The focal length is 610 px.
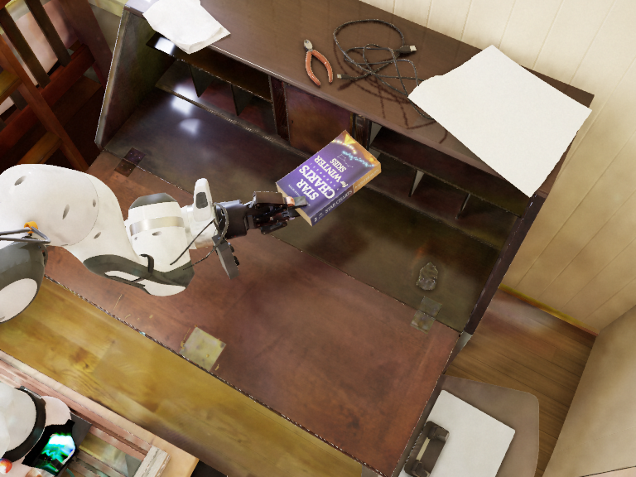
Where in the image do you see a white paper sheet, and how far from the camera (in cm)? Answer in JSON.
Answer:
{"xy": [526, 118], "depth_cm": 121.8}

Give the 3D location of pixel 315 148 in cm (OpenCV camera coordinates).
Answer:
(-0.5, -21.6, 145.9)

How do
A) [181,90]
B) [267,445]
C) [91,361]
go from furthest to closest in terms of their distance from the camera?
1. [91,361]
2. [267,445]
3. [181,90]

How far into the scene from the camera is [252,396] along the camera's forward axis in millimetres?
1260

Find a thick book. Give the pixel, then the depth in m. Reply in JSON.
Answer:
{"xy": [339, 170], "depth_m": 1.232}

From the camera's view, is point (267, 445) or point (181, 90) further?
point (267, 445)

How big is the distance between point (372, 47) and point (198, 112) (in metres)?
0.495

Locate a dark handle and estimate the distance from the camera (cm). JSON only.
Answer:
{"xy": [430, 437], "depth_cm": 148.8}

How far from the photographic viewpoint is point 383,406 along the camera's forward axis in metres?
1.244

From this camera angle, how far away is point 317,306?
133.0 centimetres

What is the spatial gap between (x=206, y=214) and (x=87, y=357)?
1.211 m

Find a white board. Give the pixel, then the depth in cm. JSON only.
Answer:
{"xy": [471, 430], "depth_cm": 151.0}

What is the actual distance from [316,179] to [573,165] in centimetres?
68.2

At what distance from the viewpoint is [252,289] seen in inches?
53.17

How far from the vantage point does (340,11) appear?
135.0 centimetres

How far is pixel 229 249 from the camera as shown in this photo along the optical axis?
110.5cm

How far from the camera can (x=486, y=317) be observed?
2142 mm

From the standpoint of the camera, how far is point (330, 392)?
125.7 centimetres

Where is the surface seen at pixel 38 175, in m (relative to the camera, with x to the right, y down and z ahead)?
(-0.350, -0.079, 0.761)

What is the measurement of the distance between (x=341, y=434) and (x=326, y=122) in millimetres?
664

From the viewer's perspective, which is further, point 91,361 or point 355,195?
point 91,361

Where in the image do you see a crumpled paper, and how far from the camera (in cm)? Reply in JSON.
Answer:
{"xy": [183, 26], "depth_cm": 133.3}

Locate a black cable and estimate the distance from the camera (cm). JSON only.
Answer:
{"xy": [410, 49], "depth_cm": 128.8}
